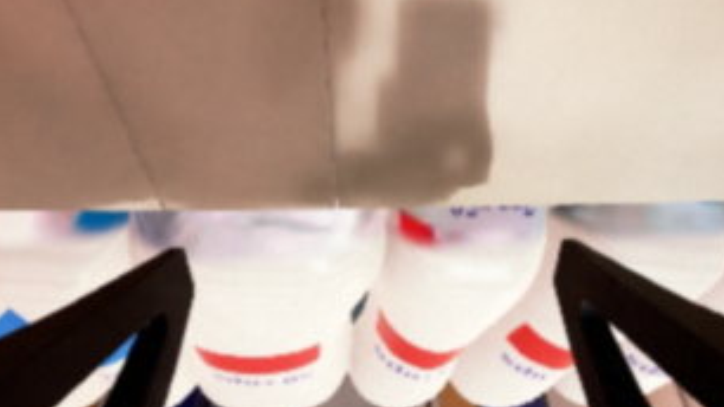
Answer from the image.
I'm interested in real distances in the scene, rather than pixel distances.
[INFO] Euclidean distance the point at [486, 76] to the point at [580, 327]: 6cm
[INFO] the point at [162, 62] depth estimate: 11cm
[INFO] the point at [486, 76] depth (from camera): 11cm
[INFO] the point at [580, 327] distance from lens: 10cm
